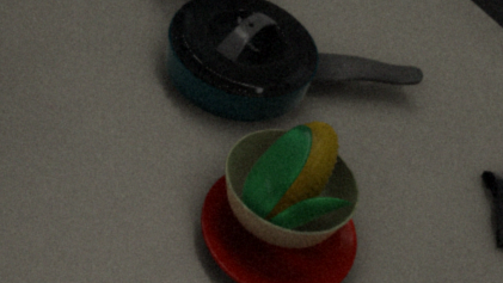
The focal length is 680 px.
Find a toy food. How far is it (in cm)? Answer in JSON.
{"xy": [277, 177], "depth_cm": 38.8}
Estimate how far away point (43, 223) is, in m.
0.39
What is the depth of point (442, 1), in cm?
67.3
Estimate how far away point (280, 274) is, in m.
0.40
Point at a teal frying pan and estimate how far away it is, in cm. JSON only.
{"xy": [226, 104], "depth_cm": 47.0}
